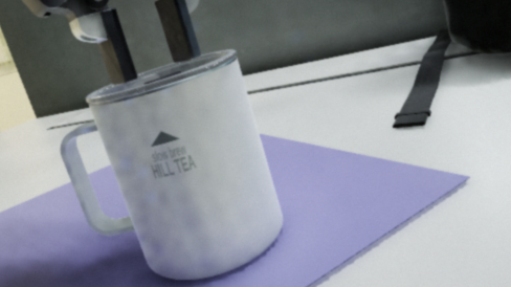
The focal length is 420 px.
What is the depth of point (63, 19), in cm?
106.4
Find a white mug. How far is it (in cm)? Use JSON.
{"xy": [225, 202], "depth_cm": 20.3}
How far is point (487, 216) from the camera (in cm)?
19.7
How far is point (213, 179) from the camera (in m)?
0.200
